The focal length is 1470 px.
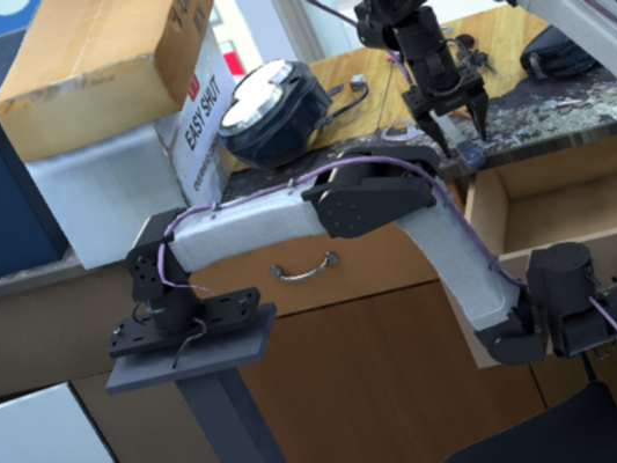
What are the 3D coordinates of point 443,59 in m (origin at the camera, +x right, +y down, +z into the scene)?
(0.174, -0.221, 1.897)

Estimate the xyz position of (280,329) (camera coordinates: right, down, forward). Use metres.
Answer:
(-0.041, 0.146, 2.192)

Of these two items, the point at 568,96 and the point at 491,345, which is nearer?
the point at 491,345

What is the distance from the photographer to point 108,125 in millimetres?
1988

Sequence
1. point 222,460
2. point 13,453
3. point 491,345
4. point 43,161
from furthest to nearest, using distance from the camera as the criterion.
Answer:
point 13,453
point 43,161
point 222,460
point 491,345

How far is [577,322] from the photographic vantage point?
1.658 meters

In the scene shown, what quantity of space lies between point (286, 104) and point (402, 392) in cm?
47.4

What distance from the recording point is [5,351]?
2.308 metres

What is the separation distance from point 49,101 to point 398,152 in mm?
566

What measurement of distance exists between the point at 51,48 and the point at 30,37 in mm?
92

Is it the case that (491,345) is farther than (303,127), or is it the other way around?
(303,127)

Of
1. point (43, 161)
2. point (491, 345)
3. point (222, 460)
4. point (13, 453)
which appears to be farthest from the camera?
point (13, 453)

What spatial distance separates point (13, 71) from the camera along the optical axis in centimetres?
206.5

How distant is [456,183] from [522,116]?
12.8 cm

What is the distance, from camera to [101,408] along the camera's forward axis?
2343 millimetres

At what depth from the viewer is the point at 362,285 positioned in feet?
6.956

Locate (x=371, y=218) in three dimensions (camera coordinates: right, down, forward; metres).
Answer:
(0.068, -0.015, 1.608)

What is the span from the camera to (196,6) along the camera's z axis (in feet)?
7.041

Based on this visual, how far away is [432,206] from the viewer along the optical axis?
159.7 cm

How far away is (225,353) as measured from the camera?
5.824 feet

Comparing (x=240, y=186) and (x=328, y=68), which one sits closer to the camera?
(x=240, y=186)

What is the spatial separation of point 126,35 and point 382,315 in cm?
54.6

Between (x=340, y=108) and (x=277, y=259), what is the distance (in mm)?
283
